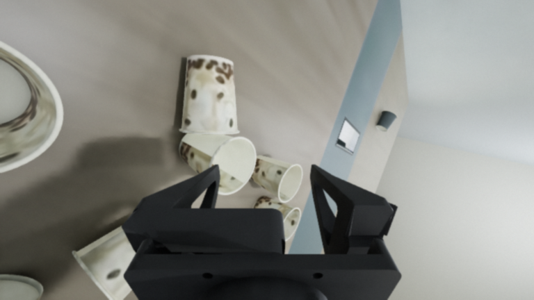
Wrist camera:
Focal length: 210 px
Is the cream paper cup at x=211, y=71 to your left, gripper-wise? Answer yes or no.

Yes.

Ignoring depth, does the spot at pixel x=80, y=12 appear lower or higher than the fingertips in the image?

Higher.

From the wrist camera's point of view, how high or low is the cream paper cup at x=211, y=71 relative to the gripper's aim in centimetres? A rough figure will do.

6 up

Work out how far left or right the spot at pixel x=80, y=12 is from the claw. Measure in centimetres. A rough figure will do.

17 left

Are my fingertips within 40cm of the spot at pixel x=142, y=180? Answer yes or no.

Yes.

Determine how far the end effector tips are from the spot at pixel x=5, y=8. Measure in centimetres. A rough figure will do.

23

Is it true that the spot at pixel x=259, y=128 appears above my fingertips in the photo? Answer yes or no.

Yes.

